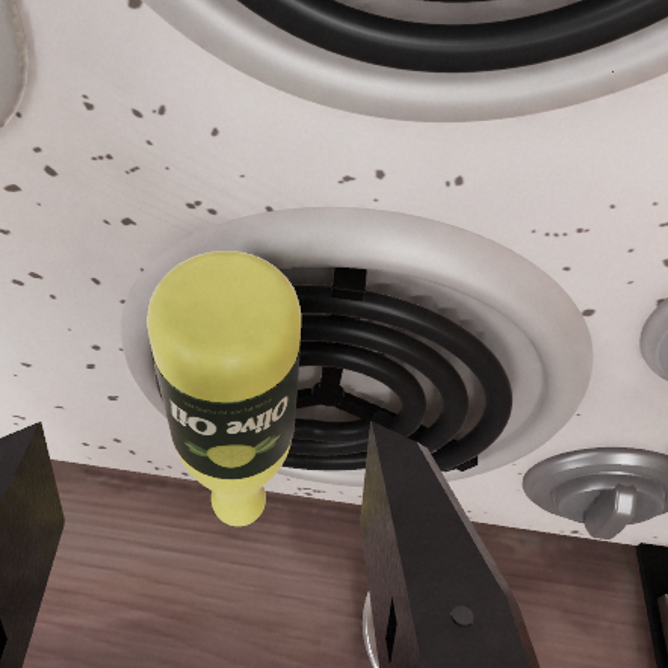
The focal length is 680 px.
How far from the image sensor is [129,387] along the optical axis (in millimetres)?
233

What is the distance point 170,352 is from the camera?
13.1 cm

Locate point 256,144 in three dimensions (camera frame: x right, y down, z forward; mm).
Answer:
(-17, -41, 143)

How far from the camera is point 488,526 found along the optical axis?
0.975 feet

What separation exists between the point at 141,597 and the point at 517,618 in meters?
0.21

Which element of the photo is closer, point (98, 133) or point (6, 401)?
point (98, 133)

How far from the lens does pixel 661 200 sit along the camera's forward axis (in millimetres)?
148

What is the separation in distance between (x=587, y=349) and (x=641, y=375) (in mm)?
26

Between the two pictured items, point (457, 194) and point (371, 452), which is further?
point (457, 194)

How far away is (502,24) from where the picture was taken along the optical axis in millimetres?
106

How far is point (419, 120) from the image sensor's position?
127 millimetres

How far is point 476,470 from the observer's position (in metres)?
0.24

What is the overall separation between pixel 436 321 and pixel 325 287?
28mm

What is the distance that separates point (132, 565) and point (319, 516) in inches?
3.14

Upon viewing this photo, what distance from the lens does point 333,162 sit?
5.74 inches

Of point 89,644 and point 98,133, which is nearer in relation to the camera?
point 98,133

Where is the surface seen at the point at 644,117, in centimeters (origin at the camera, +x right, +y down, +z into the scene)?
(5.8, -4.1, 13.2)

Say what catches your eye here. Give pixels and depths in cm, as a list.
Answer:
- yellow bottle (213, 303): 13.6 cm
